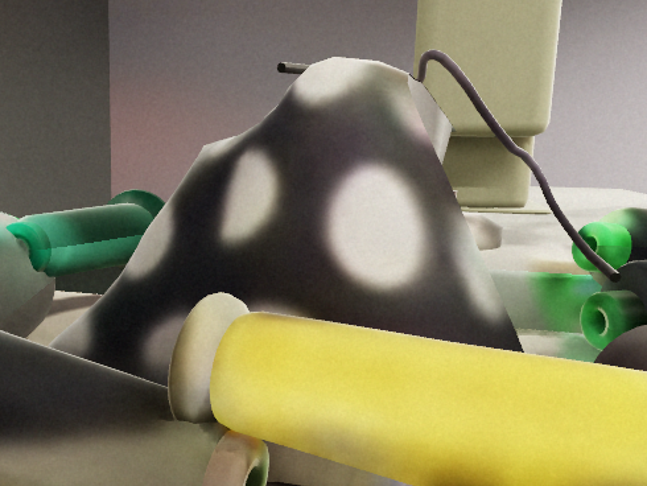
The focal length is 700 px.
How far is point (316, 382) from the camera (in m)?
0.15
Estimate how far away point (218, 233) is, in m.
0.20
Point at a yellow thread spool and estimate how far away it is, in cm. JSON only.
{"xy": [421, 421], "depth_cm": 13.7}
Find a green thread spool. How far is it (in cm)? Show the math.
Location: (74, 230)
Edges: (83, 208), (98, 269)
Apparent span = √((98 − 83)² + (269 − 208)²) = 63 px
Physical span ≈ 3.2 cm
Distance from the camera = focal length × physical span / apparent span = 700 × 3.2 / 63 = 35.6 cm
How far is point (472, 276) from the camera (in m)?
0.20
